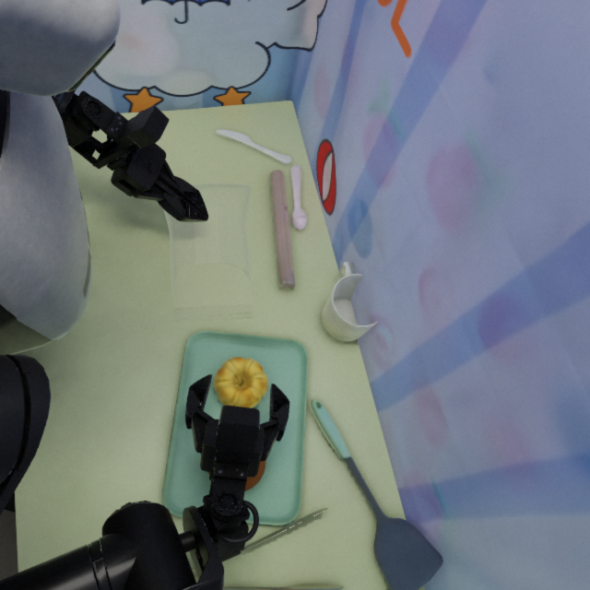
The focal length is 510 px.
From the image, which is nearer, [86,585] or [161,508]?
[86,585]

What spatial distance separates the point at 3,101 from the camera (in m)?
0.347

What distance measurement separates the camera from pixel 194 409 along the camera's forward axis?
2.382ft

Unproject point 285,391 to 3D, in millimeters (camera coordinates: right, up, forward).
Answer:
(-17, -170, 908)

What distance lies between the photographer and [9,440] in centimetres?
31.4

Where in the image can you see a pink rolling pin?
(286, 263)

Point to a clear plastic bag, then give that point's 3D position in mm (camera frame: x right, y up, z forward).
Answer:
(206, 255), at (-155, 69, 904)

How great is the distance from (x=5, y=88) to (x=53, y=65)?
0.032m

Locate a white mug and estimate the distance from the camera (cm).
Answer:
(340, 300), 98.8 cm

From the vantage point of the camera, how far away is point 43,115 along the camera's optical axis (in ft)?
1.330

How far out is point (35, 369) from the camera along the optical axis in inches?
13.57

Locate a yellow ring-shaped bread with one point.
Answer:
[235,387]

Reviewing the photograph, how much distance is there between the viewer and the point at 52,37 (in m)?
0.264

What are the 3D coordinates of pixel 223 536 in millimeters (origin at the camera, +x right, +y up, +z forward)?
(-80, -270, 573)

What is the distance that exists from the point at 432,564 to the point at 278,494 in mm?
262

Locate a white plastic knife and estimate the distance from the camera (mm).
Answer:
(268, 152), 1089 mm

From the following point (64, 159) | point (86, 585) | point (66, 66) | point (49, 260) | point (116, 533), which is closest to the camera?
point (66, 66)

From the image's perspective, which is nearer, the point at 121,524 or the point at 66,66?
the point at 66,66

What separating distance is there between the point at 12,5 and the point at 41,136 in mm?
165

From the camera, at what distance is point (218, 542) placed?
1.877ft

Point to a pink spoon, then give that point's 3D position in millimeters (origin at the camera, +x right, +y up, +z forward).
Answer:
(296, 171), at (3, 259, 1082)

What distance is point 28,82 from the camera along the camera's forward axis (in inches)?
11.35

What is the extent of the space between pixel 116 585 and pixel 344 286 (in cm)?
58.6
